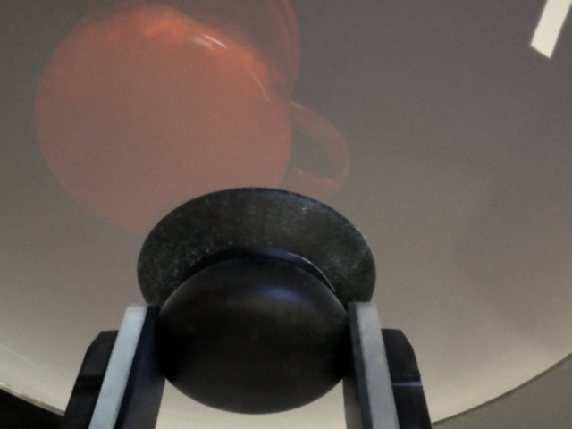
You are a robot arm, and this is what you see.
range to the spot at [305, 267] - 12.6 centimetres
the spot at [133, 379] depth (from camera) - 10.6 centimetres
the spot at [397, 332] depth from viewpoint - 12.0 centimetres
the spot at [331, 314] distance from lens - 11.5 centimetres
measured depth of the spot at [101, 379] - 11.1 centimetres
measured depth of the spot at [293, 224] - 12.4 centimetres
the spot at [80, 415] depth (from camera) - 10.5 centimetres
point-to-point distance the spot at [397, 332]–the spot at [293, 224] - 3.3 centimetres
